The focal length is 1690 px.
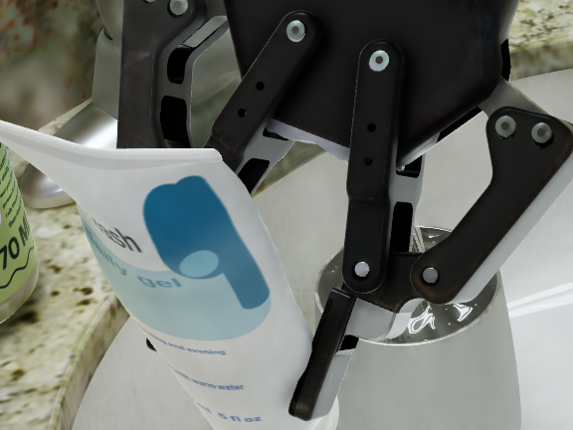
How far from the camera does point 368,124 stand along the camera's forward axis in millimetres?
454

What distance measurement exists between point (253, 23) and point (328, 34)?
0.90 inches

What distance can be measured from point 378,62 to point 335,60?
0.02 metres

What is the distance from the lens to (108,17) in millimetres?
726

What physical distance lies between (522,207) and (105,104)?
342 mm

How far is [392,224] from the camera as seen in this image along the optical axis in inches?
18.84

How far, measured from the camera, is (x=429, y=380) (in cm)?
69.5

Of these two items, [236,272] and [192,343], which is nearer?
[236,272]

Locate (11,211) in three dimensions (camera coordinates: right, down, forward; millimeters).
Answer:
(-107, -1, 656)

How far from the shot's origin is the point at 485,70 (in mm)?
451

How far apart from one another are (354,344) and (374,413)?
0.762 ft

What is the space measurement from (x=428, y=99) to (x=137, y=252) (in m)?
0.11

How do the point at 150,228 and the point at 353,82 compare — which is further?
the point at 353,82

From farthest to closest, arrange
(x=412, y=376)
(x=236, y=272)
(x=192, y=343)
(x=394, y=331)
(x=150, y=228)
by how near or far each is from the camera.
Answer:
(x=412, y=376) > (x=394, y=331) > (x=192, y=343) > (x=236, y=272) > (x=150, y=228)

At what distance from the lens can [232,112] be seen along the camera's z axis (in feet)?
1.53

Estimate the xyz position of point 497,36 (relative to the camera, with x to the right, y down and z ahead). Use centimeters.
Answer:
(5.7, -4.8, 45.4)

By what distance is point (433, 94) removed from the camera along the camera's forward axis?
1.492 feet

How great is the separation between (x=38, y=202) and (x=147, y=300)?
332 millimetres

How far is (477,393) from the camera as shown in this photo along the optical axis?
0.71m

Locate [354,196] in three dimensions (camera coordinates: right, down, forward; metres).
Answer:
(0.018, -0.005, 0.456)

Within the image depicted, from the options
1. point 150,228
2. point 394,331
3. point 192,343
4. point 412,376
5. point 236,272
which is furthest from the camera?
point 412,376

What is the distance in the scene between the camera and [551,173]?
1.447 feet
